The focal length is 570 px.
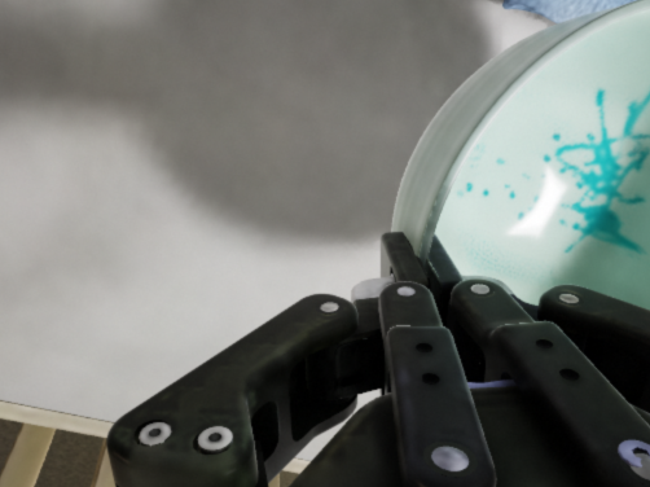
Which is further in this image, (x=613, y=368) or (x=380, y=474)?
(x=613, y=368)

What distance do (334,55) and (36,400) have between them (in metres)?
0.228

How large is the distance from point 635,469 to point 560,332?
33mm

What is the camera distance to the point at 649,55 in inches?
7.67

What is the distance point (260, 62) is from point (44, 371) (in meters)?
0.187

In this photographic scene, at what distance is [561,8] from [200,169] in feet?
0.559

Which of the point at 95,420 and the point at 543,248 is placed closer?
the point at 543,248

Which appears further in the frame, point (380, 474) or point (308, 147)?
point (308, 147)

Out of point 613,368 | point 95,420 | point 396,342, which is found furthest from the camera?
point 95,420

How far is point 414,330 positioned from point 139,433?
1.99 inches

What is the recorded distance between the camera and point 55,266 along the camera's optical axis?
0.872 feet

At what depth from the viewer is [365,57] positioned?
10.10 inches

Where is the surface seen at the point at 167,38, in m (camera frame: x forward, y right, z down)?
(0.236, -0.065, -0.085)

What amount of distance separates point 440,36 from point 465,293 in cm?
17.0

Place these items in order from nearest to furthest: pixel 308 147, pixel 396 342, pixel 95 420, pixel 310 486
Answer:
pixel 310 486 < pixel 396 342 < pixel 308 147 < pixel 95 420

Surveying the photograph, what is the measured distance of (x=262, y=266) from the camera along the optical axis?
0.947 feet

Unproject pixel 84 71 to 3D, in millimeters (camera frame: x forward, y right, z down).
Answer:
(235, -99, -71)

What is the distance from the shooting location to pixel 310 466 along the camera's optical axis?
0.086 m

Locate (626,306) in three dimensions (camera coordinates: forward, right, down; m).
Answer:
(0.122, 0.065, 0.013)

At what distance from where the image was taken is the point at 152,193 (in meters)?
0.261

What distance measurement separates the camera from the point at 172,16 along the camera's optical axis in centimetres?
23.3

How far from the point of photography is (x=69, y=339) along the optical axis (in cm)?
28.3

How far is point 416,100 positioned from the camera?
27.0cm
